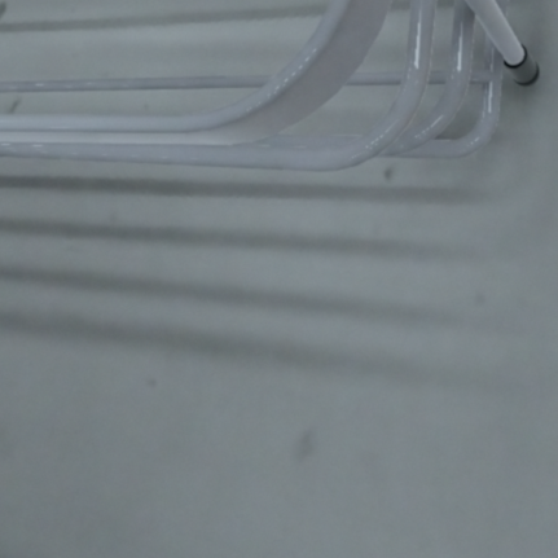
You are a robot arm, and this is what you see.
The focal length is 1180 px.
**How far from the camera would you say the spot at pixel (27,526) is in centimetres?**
28.6

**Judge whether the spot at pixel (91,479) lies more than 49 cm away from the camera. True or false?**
false

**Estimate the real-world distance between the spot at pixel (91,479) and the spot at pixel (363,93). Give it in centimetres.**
11.0

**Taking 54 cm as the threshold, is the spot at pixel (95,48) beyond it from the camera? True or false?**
false

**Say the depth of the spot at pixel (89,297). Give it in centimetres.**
28.3

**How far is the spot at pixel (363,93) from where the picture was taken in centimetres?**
25.2

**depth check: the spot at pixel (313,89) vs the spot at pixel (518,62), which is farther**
spot at pixel (518,62)

